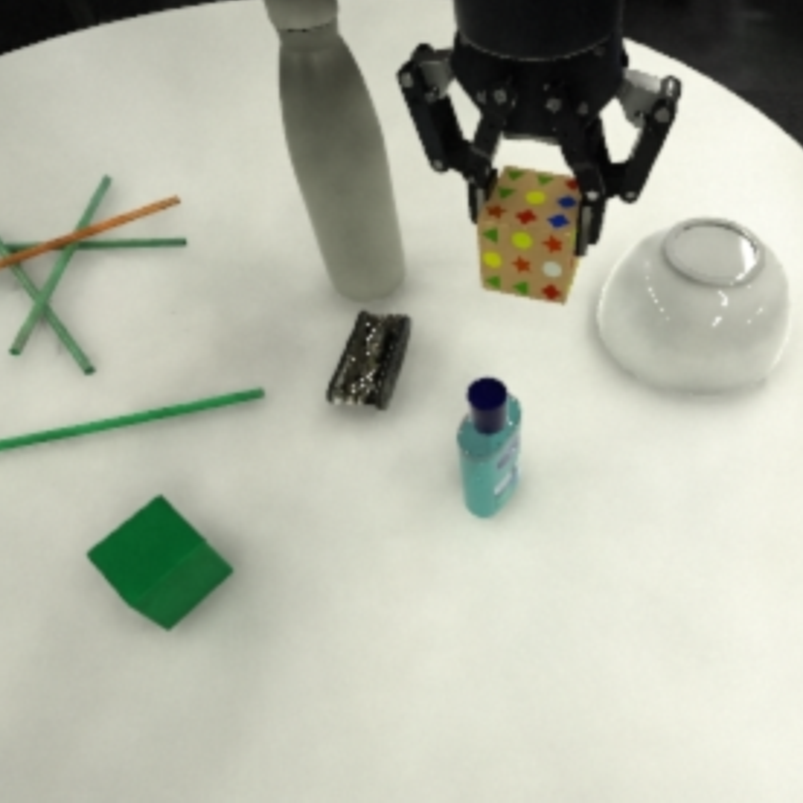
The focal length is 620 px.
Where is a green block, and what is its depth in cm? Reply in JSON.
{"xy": [138, 554], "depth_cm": 36.2}
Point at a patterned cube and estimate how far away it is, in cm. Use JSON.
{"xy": [525, 245], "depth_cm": 35.0}
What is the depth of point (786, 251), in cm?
57.8
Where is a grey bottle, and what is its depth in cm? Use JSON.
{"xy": [315, 135], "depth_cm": 41.7}
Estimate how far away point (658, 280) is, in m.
0.459
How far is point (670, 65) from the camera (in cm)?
79.0
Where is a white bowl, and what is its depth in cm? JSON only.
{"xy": [722, 318], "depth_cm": 44.3}
